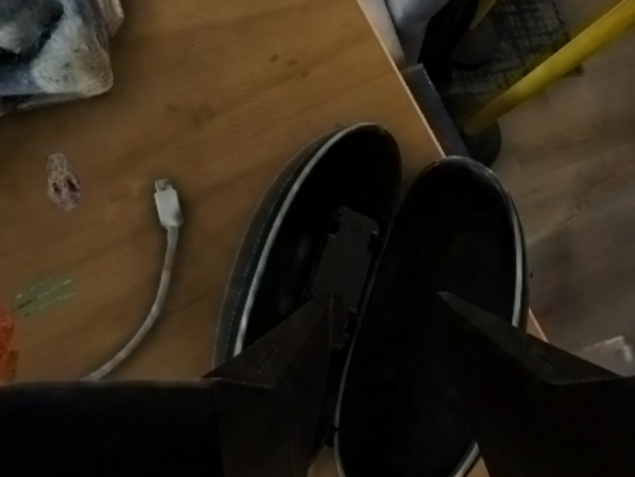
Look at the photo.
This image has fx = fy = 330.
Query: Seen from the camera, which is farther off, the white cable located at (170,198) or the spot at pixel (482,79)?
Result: spot at pixel (482,79)
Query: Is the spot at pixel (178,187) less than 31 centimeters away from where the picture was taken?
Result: yep
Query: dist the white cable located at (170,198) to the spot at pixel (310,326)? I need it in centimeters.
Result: 11.7
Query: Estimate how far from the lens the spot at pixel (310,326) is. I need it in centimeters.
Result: 8.2
